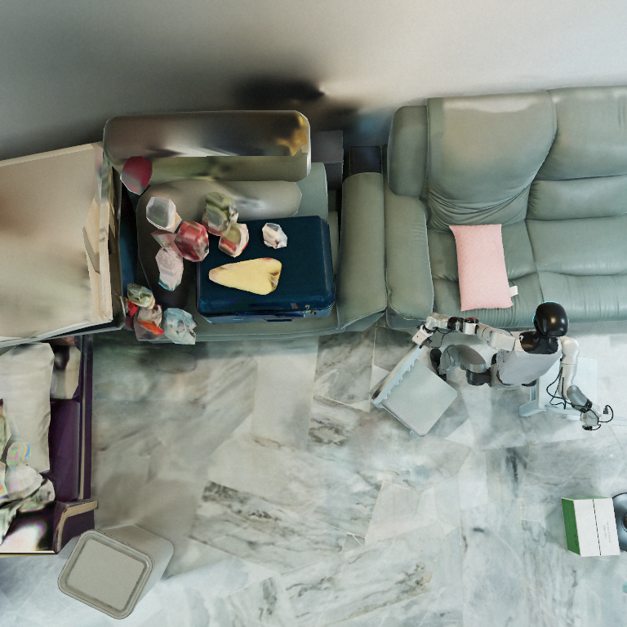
Input: What is the depth value of the grey hamper at (163, 546)? No need to be exact. Tell me briefly.
Output: 3.2 metres or so.
Input: From where this photo was taken, how far away is the yellow wedge at (243, 274)? No need to be exact. Tell me briefly.
Output: Close to 2.9 metres.
Input: Estimate the distance from the camera to the pink pillow at (486, 291). No need to be exact. Tell me briefly.
Output: 3.1 metres, roughly.
Input: I'd like the distance from the camera to the grey-beige container at (115, 562). No need to be exact. Tell me briefly.
Output: Close to 2.8 metres.
Input: Estimate the distance from the camera to the carton at (602, 539). No need to be exact. Tell me briefly.
Output: 3.2 metres, roughly.
Input: Looking at this photo, what's the depth of the point at (378, 192)? No need to be exact. Tell me briefly.
Output: Maybe 3.2 metres.
Input: does the camera sit more than 6 metres from the point at (313, 312)
Answer yes or no.
Output: no
Input: Along the viewing direction, how far away is the point at (294, 395)? No need to be exact. Tell me briefly.
Output: That's 3.5 metres.
